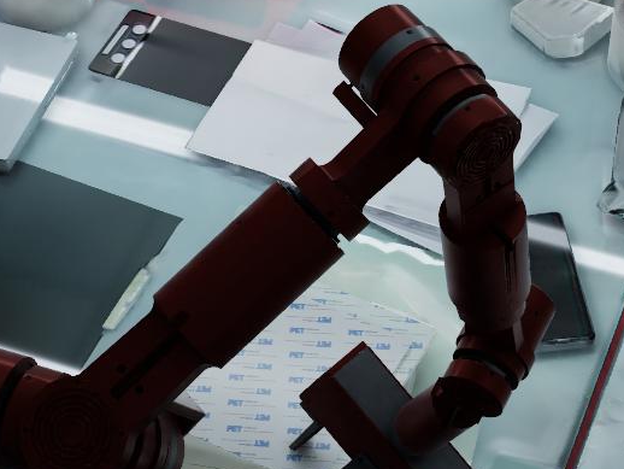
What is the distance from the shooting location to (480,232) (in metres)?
1.49

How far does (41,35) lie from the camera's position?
2.32 metres

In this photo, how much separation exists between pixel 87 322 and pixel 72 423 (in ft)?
2.12

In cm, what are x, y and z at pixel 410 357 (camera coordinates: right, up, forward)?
(8.8, -11.0, 197.1)

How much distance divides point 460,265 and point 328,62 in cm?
82.1

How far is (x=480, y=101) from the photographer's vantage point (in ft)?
4.62

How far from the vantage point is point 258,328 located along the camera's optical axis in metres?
1.44

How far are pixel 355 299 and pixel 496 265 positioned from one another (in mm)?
530

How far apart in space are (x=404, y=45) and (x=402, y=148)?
6.8cm

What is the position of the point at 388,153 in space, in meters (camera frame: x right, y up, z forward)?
(0.050, 0.053, 1.441)

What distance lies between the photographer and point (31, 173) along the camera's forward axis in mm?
2221

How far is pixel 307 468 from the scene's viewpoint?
1892 millimetres

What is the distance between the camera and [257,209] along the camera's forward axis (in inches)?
56.42

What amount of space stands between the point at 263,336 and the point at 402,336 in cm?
12.6

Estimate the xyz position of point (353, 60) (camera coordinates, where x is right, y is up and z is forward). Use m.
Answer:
(0.027, 0.114, 1.455)

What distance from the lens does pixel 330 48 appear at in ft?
7.59

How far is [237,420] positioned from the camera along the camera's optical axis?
1.93 meters
